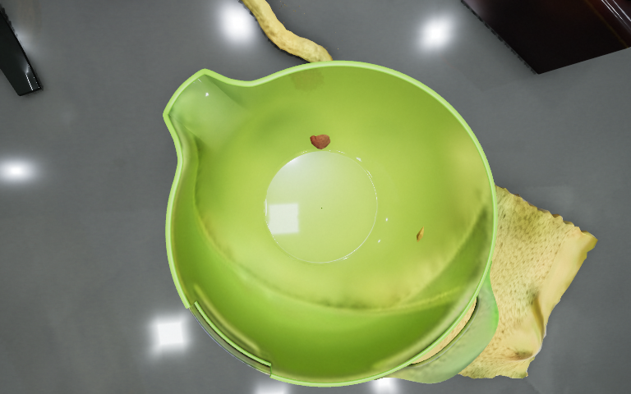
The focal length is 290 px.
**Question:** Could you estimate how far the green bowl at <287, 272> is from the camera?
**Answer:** 9.8 inches, roughly.

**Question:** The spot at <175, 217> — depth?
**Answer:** Looks like 6.3 inches.

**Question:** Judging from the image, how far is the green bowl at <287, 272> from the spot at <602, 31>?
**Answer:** Around 10.8 inches, point to point.

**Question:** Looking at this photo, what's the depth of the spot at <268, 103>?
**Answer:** The depth is 7.1 inches.

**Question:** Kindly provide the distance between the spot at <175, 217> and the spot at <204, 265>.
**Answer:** About 1.9 inches, straight-line.

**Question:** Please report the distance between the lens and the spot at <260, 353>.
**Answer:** The depth is 7.2 inches.

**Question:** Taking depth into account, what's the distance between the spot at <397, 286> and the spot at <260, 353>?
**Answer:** Roughly 4.5 inches in a straight line.

